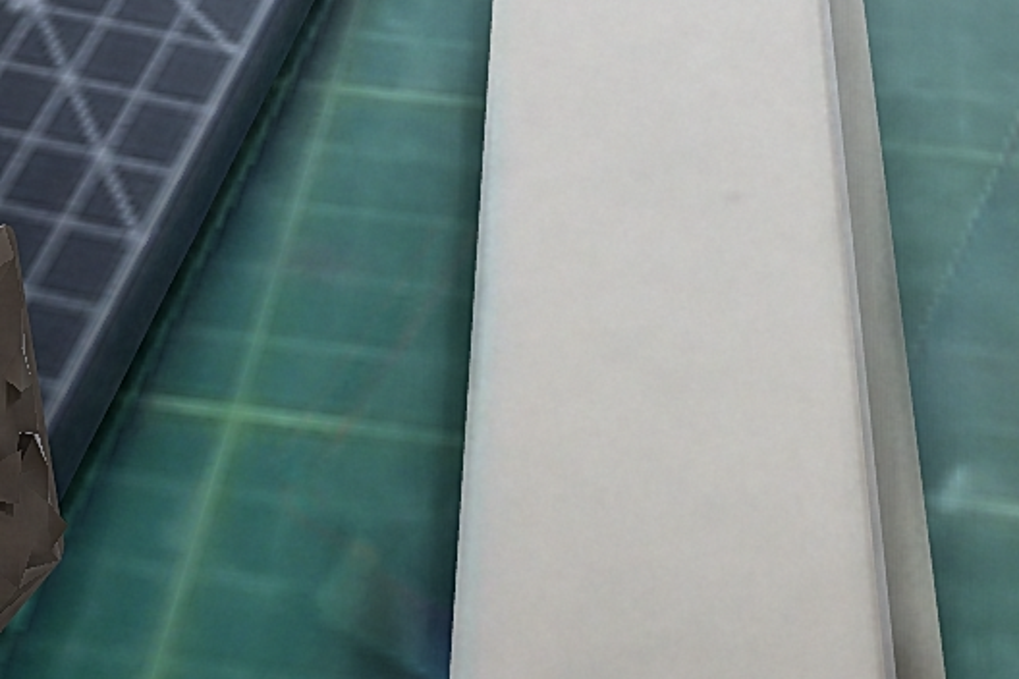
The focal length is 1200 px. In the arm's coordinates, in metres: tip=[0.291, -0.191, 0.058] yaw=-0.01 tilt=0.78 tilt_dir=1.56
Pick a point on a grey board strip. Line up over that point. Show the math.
Grey board strip: pixel (632, 330)
Going straight down, the gripper lands at: (631, 541)
Error right in the image ≈ 0.001 m
Error up in the image ≈ 0.023 m
Image right, in the arm's axes = (cos(yaw), sin(yaw)) = (cos(-0.01), sin(-0.01)) = (1.000, -0.010)
Image up, in the arm's axes = (-sin(yaw), cos(yaw)) = (0.010, 1.000)
Move = error right × image right + error up × image up = 0.001 × (1.000, -0.010) + 0.023 × (0.010, 1.000) = (0.001, 0.023) m
Target = tip + move = (0.291, -0.191) + (0.001, 0.023) = (0.292, -0.168) m
Length of the move = √(0.001² + 0.023²) = 0.023 m
Lined up before moving (within 0.02 m)? 0.023 ≥ 0.02, so no
